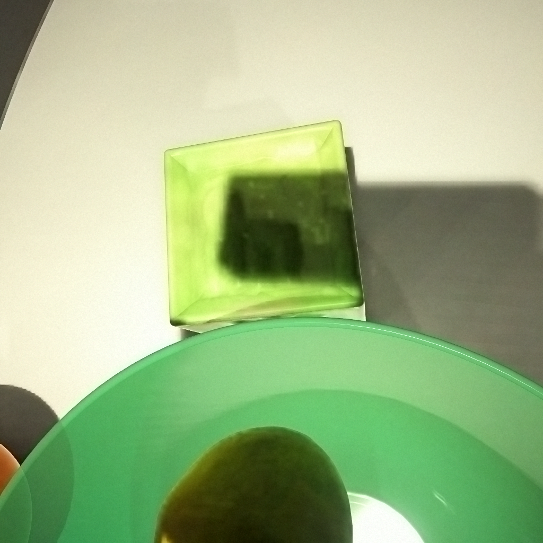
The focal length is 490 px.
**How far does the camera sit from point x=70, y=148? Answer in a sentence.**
The z-distance from the camera to point x=70, y=148 is 22.0 centimetres.

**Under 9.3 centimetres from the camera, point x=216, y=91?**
no

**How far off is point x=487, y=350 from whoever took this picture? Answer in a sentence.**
The estimated depth of point x=487, y=350 from the camera is 16.8 centimetres.

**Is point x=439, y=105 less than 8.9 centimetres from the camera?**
no

